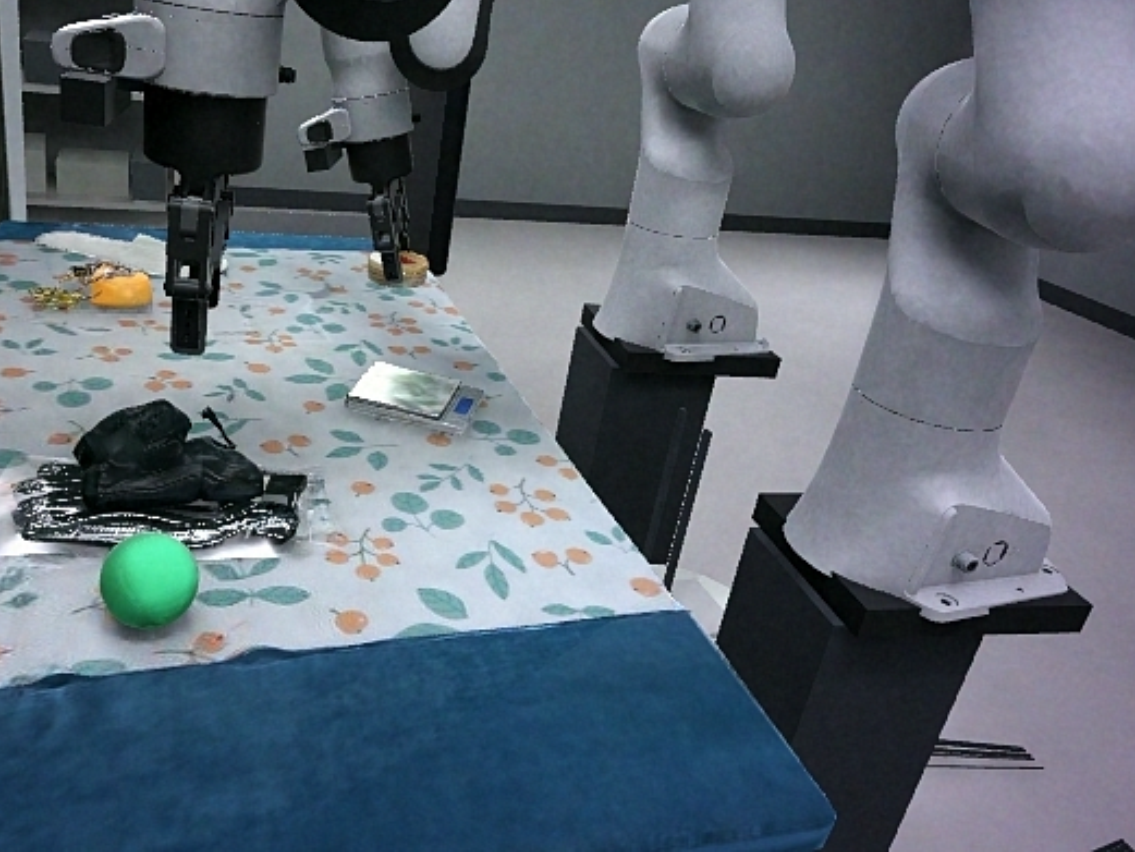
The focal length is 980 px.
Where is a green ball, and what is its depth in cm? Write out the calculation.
Position in the image: (133, 593)
Endpoints: (113, 615), (183, 544)
Apparent size = √((183 − 113)² + (615 − 544)²) = 100 px
True size ≈ 6.1 cm
Depth = focal length × true size / apparent size = 980 × 6.1 / 100 = 59.8 cm
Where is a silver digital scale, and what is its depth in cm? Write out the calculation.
Position in the image: (419, 399)
Endpoints: (357, 383), (474, 412)
Apparent size = √((474 − 357)² + (412 − 383)²) = 121 px
True size ≈ 12.4 cm
Depth = focal length × true size / apparent size = 980 × 12.4 / 121 = 100.4 cm
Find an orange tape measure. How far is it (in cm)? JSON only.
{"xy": [125, 288], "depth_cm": 113.3}
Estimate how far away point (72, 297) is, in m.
1.12
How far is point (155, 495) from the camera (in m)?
0.72
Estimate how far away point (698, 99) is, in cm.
105.6
